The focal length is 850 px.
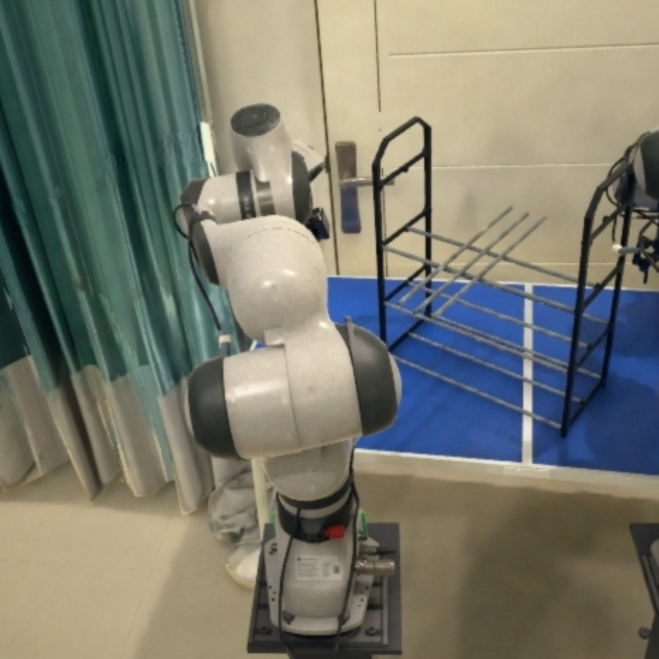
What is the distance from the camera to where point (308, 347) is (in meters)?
0.839

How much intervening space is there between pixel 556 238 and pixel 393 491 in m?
0.895

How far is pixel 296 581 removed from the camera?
4.151ft

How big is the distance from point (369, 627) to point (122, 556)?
4.194 ft

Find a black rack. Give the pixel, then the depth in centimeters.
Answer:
(393, 174), 159.2 centimeters

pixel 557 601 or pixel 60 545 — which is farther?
pixel 60 545

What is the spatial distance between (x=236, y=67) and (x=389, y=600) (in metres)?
1.194

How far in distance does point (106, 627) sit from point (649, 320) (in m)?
1.528

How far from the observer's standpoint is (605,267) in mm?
2106

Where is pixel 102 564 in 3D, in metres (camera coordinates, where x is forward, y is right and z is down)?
(2.360, -0.627, 0.650)

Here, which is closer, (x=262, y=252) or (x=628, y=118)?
(x=262, y=252)

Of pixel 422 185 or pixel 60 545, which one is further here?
pixel 60 545

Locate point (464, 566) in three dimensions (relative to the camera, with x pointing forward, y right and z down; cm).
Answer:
(227.8, 35.6, 62.5)

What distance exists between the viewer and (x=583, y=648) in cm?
206.8

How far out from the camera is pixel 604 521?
93.17 inches

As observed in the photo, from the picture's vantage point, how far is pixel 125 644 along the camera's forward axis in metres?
2.157

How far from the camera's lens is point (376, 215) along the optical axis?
159.3 centimetres

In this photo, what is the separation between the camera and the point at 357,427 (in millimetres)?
838
